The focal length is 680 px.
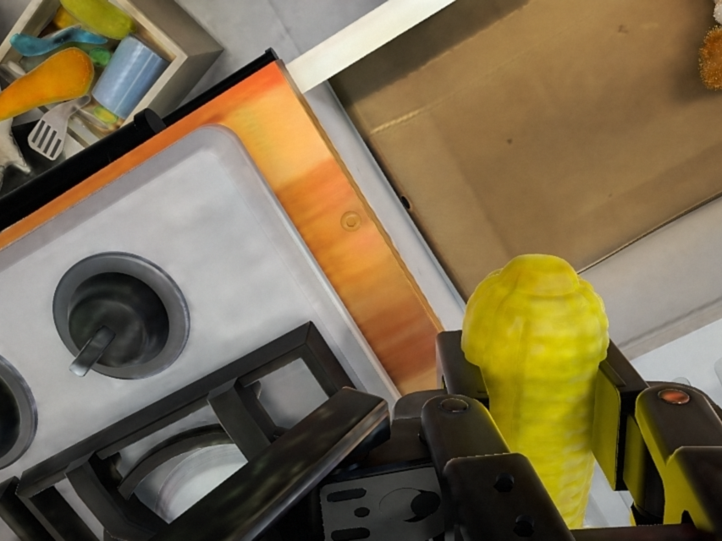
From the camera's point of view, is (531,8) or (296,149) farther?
(531,8)

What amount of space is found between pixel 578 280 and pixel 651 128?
0.695 ft

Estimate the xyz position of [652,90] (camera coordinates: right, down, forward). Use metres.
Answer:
(0.134, -0.083, 0.312)

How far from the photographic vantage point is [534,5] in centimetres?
29.8

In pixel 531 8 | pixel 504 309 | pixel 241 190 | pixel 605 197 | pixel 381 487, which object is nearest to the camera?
pixel 381 487

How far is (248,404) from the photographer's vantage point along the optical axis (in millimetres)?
242

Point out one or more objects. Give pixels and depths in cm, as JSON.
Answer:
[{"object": "stove knob", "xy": [113, 303], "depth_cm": 23.3}]

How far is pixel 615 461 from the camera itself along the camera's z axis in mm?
132

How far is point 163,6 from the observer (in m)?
0.71

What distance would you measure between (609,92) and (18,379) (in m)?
0.28

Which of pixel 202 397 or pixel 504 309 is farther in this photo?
pixel 202 397

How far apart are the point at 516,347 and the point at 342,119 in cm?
19.1

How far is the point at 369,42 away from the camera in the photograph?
0.24 meters

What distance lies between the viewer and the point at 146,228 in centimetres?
24.0

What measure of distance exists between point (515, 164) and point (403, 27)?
0.11 metres

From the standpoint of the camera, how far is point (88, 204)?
240 mm

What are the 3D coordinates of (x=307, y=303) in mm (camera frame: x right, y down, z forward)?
(-19, 12, 245)

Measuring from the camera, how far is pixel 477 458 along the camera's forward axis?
96mm
